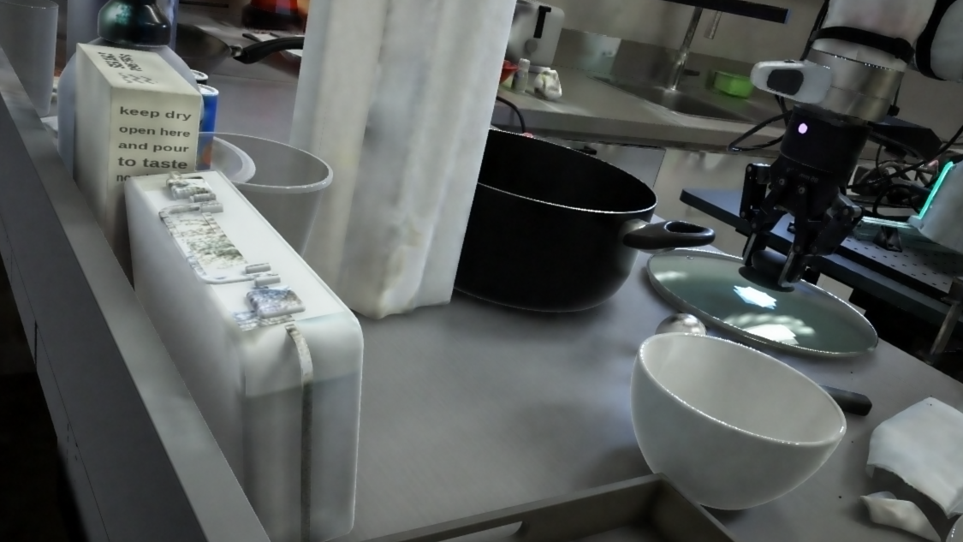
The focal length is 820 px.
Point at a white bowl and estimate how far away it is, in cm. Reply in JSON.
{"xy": [737, 424], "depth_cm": 56.9}
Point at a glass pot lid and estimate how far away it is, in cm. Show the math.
Pixel: (756, 308)
Edge pixels: (648, 260), (878, 336)
Span in pixels = √((878 - 648)² + (336 - 260)²) = 242 px
True span ≈ 24.6 cm
Distance from the camera = focal length × true span / span in pixels = 820 × 24.6 / 242 = 83.4 cm
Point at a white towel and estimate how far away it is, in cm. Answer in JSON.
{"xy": [914, 444], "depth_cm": 61.2}
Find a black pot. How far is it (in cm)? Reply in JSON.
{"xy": [577, 234], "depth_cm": 68.5}
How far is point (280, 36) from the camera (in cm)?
152.6
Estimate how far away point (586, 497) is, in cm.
43.6
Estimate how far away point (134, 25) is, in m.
0.562
